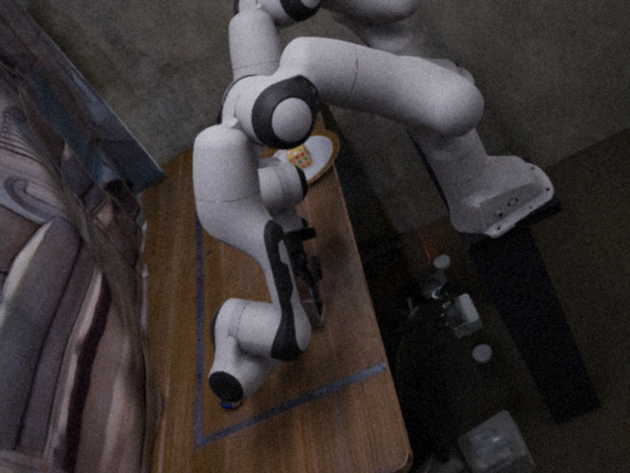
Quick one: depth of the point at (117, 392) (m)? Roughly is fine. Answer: 1.4
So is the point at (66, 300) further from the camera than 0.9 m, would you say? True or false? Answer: true
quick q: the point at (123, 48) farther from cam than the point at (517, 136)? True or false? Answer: false
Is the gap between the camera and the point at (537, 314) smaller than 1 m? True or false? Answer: false
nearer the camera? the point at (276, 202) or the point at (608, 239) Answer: point at (276, 202)
